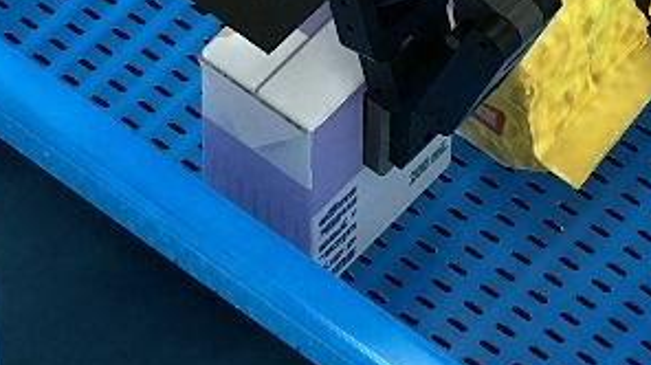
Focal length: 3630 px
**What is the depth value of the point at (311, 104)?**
0.980 m.

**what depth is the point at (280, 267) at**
0.949 m.

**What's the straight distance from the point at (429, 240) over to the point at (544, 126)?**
0.052 m.

